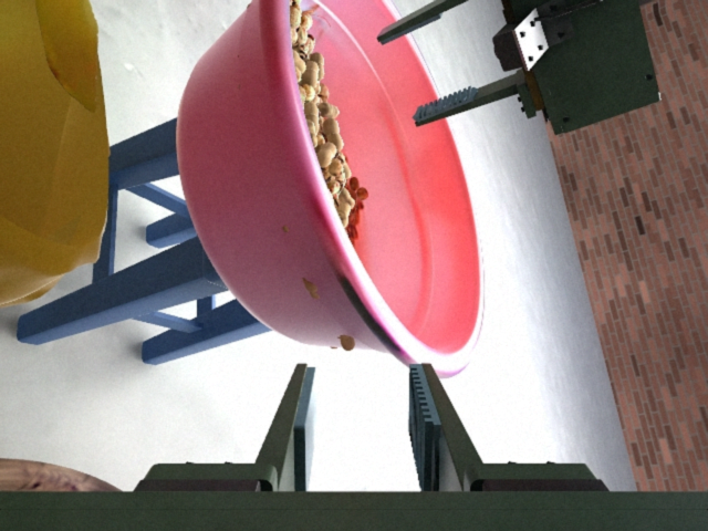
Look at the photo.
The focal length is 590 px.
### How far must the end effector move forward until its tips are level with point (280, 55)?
About 19.2 centimetres.

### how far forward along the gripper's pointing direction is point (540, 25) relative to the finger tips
About 21.3 centimetres.

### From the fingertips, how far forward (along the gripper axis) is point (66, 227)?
About 27.1 centimetres.

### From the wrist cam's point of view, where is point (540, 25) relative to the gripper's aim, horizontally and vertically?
11.7 centimetres to the right; 16.4 centimetres up.

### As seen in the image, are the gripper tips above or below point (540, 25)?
Below.

